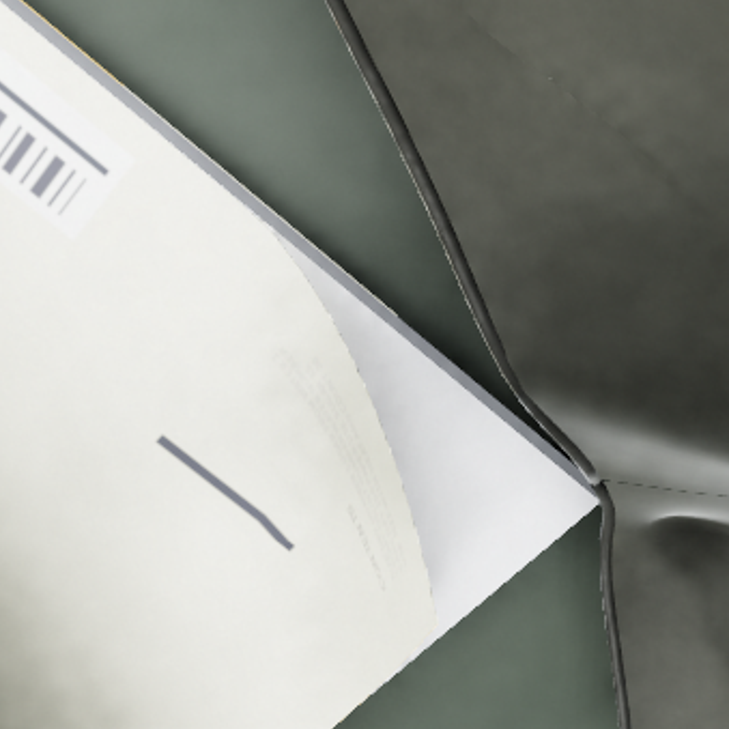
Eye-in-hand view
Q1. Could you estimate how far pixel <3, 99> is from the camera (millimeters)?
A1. 169

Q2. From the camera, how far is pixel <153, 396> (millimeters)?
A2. 189

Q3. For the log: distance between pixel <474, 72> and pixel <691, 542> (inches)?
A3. 4.0

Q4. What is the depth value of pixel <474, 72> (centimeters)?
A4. 12.0

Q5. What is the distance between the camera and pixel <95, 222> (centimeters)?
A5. 17.6

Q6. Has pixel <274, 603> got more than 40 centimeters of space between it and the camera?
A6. No.

